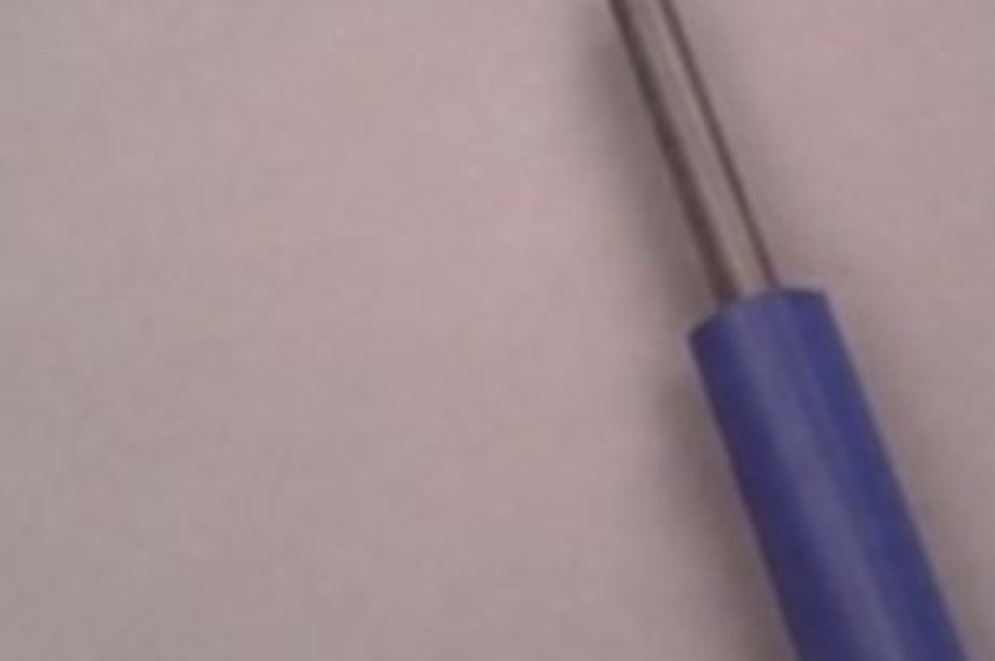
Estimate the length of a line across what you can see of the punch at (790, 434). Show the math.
Actual span ~ 1.4 cm
Edge pixels: (727, 459), (870, 404)
Span in pixels = sqrt((870 - 727)**2 + (459 - 404)**2) = 153 px
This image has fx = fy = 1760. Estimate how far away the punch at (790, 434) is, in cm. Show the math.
Distance = focal length * actual span / span in pixels = 1760 * 1.4 / 153 = 16.1 cm
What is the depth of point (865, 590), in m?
0.152
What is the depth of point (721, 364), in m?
0.165
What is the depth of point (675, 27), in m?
0.187
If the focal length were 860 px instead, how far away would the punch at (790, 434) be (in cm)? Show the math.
Distance = focal length * actual span / span in pixels = 860 * 1.4 / 153 = 7.9 cm
